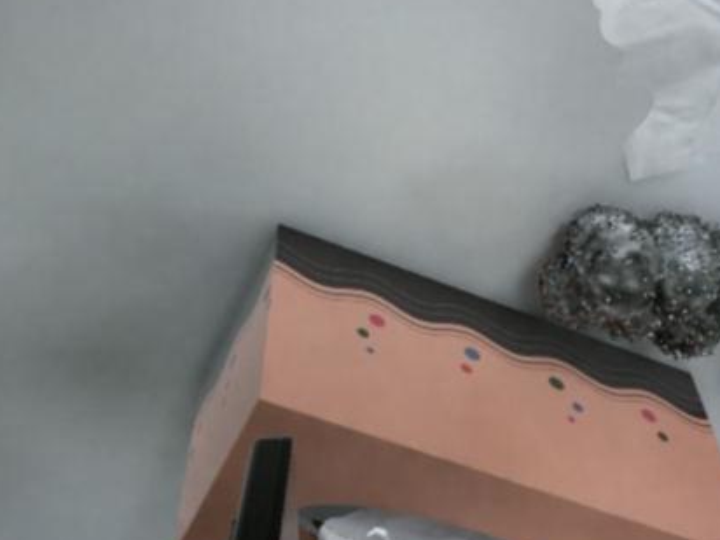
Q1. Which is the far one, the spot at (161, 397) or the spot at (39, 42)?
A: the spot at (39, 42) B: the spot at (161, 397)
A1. B

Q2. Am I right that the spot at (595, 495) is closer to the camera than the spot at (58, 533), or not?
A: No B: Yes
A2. B

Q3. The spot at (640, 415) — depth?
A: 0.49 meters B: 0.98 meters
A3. A

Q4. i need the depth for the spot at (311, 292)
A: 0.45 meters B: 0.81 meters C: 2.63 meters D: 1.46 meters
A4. A

